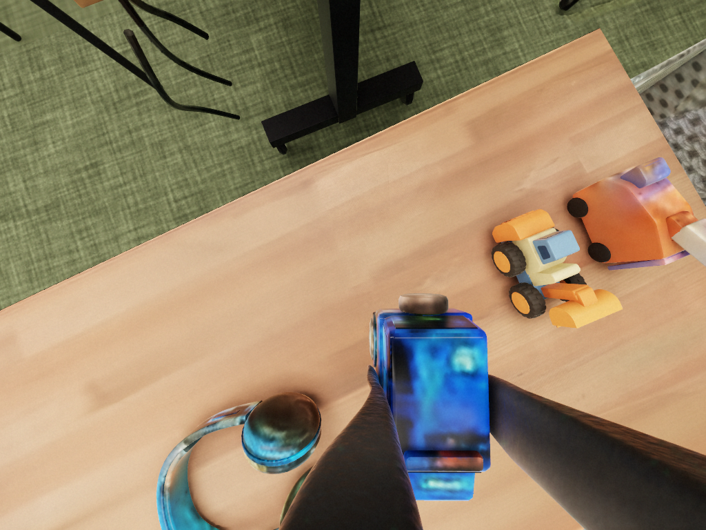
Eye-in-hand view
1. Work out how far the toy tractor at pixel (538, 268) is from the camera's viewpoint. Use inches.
8.8 in
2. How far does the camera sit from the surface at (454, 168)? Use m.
0.272 m
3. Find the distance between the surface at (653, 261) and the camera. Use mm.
214 mm
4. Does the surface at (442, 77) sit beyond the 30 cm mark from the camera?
Yes
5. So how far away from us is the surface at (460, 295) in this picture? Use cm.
26.3 cm
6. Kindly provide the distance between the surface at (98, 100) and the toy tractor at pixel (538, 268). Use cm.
119.0 cm
